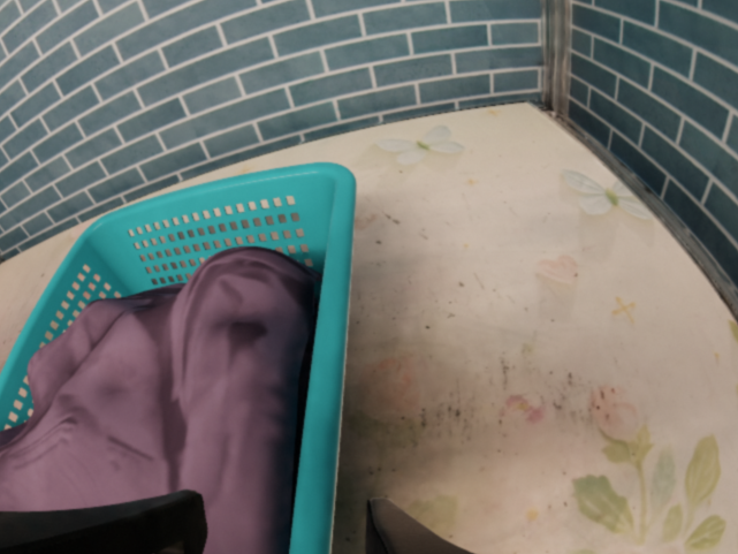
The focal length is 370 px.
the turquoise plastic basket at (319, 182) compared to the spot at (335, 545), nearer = the spot at (335, 545)
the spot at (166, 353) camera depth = 16.4 cm
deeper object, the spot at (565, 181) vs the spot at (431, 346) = the spot at (565, 181)
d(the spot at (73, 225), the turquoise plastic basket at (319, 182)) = 62.2 cm
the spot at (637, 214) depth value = 31.2 cm
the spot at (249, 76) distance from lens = 45.4 cm
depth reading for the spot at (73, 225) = 55.8 cm
